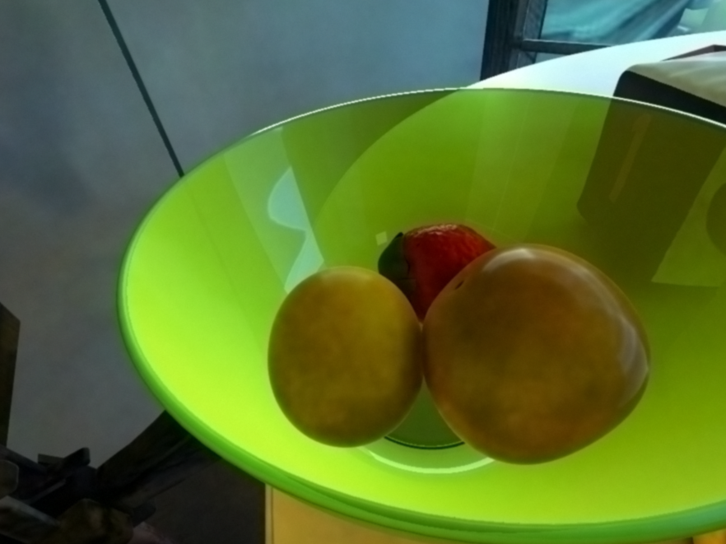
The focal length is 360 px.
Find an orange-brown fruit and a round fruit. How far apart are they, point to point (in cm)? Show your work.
Orange-brown fruit: pixel (531, 330), depth ≈ 8.3 cm
Round fruit: pixel (341, 362), depth ≈ 9.4 cm
Offset in the image plane ≈ 4.5 cm
Depth offset = 9.4 - 8.3 = 1.1 cm
Straight-line distance = sqrt(offset in the image plane^2 + depth offset^2) = sqrt(4.5^2 + 1.1^2) = 4.6 cm
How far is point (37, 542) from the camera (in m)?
0.19
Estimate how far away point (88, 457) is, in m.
0.21
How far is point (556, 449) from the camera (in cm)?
8.7
